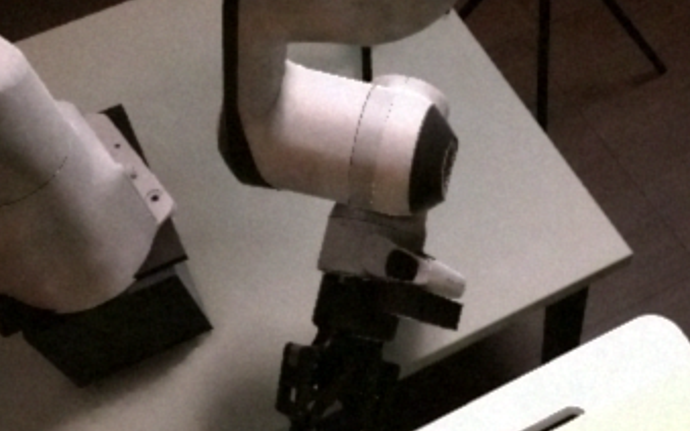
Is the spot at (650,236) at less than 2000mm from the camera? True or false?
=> true
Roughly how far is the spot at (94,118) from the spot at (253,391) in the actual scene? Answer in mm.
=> Looks like 314mm.
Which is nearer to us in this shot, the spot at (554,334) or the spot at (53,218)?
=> The spot at (53,218) is nearer.
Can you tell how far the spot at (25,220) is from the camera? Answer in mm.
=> Its depth is about 730mm.
